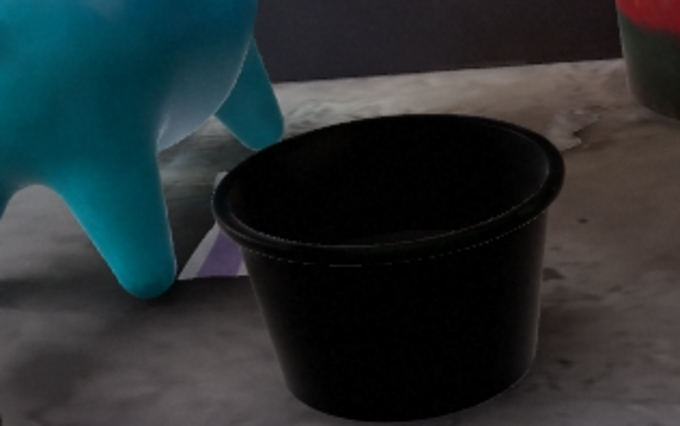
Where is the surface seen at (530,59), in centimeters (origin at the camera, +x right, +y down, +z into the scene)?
(20.0, -16.2, 192.7)

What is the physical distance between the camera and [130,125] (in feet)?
4.793

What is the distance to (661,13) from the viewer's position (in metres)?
1.680

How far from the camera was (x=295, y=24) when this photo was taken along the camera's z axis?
6.412ft

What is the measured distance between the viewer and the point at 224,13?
156.9 cm

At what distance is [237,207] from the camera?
1326 mm

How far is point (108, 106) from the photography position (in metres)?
1.442

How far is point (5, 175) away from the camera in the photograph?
1487mm

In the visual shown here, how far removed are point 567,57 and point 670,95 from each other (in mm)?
221

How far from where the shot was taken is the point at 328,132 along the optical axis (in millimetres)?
1401

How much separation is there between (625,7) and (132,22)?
0.521 meters

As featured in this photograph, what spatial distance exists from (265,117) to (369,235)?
0.359 metres

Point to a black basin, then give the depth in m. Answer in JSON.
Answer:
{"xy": [407, 244], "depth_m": 1.190}

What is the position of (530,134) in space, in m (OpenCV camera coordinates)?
(0.139, -0.057, 1.341)
